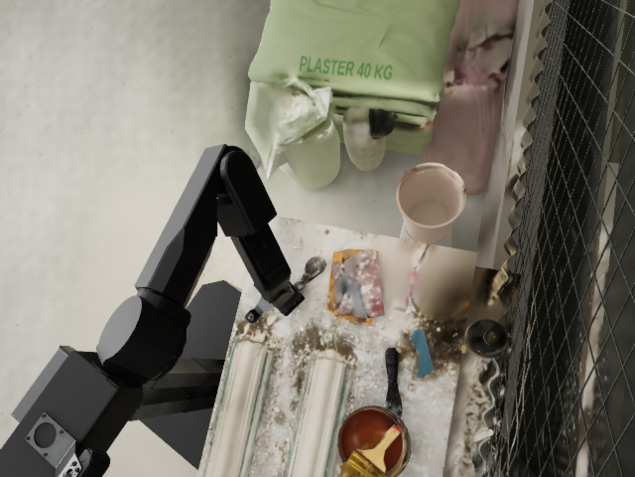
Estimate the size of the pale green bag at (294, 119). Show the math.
True size ≈ 36.4 cm
Edges: (289, 176), (297, 87)
Size in the image = √((297 − 289)² + (176 − 87)²) = 89 px
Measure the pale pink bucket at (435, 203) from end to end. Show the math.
True size ≈ 20.9 cm
Edges: (399, 181), (455, 219)
Size in the image = √((455 − 399)² + (219 − 181)²) = 68 px
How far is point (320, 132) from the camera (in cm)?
193.0
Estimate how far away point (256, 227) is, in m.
1.072
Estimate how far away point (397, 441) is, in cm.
125.5
